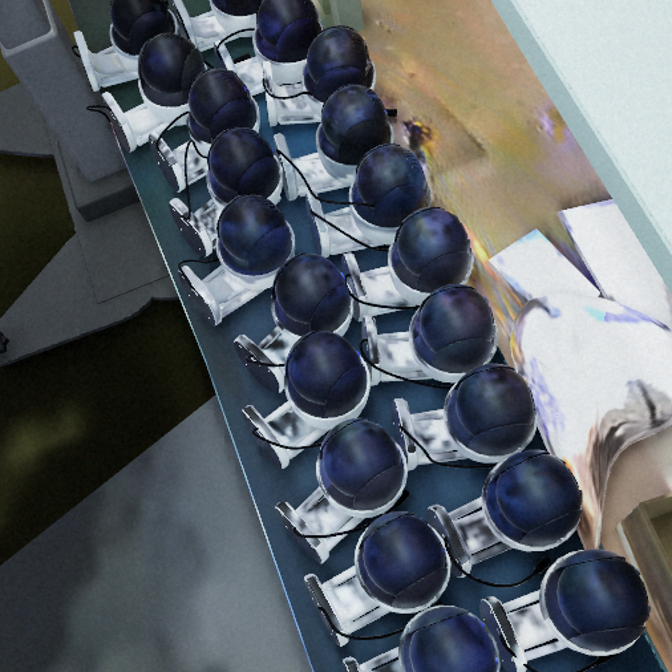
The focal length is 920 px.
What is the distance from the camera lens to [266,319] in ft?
4.286

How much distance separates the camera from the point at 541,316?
1.216 m

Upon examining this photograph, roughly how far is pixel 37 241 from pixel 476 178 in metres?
1.329

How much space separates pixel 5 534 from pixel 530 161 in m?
1.394

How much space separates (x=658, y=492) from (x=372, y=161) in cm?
52.9

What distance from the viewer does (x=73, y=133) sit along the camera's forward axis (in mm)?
1962

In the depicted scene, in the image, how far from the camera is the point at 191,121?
4.331ft

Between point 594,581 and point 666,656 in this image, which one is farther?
point 666,656

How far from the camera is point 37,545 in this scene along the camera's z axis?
6.535 feet

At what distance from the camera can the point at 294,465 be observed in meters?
1.230

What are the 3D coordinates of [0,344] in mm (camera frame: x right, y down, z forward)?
(-772, 20, 2051)

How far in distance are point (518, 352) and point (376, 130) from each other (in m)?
0.344

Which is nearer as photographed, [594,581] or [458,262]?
[594,581]

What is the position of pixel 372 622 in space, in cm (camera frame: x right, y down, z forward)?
(4.0, 34.5, 115.4)

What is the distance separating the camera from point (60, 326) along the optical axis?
6.927 feet

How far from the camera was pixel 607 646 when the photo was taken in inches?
39.66

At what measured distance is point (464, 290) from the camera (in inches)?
44.49

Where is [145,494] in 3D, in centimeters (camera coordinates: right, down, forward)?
(-42.0, 34.7, 200.7)

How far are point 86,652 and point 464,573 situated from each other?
1.144m

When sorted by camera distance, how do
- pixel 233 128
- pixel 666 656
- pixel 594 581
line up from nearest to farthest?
pixel 594 581, pixel 666 656, pixel 233 128

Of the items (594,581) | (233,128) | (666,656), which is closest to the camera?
(594,581)

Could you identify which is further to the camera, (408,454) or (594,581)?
(408,454)

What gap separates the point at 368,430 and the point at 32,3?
42.44 inches
